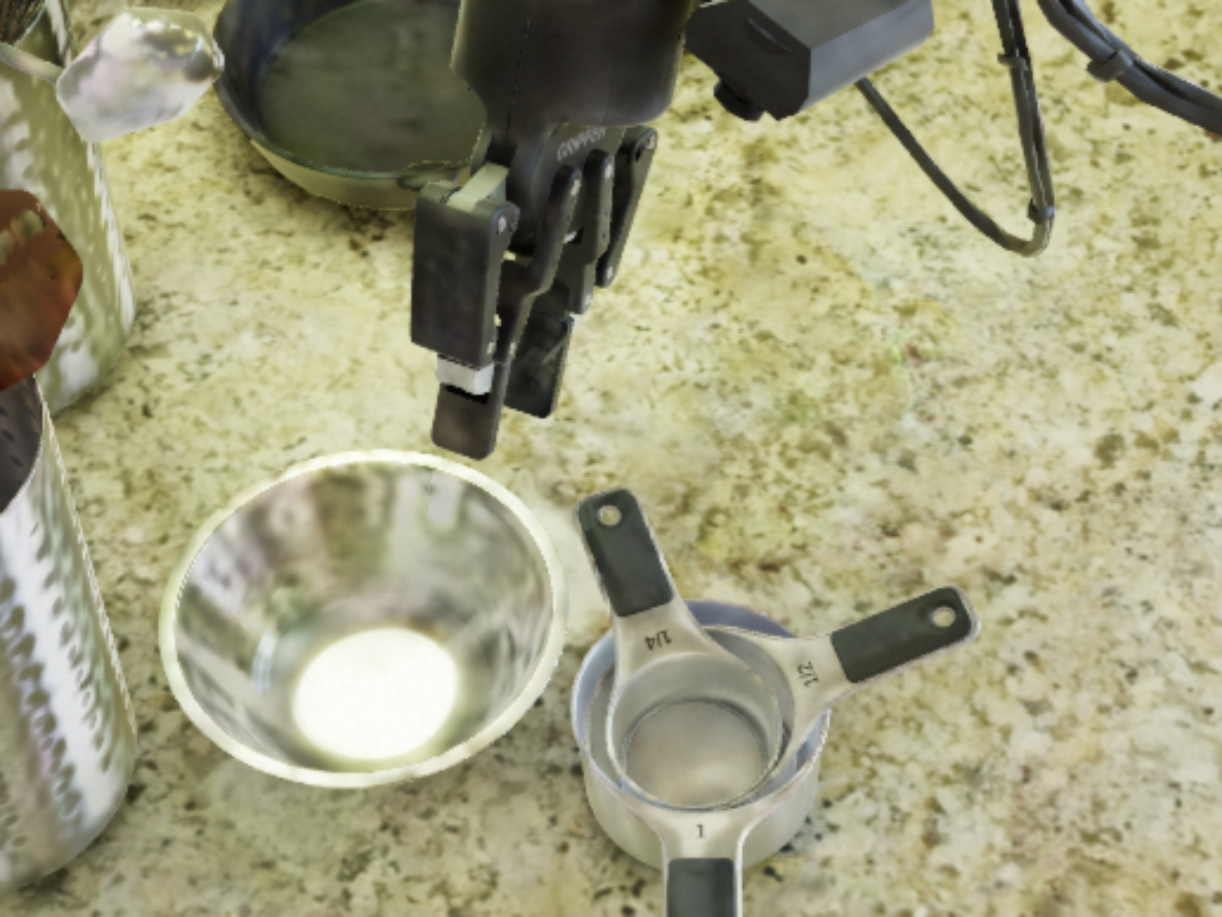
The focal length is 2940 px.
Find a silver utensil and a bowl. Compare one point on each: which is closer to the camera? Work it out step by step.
Silver utensil: pixel (138, 43), depth ≈ 92.5 cm
Bowl: pixel (327, 573), depth ≈ 105.9 cm
Comparison: 92.5 < 105.9
Closer: silver utensil
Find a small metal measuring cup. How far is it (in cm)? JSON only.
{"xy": [660, 707], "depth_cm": 101.6}
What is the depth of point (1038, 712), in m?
1.03
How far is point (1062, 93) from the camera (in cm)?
122.3
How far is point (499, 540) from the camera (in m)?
1.03
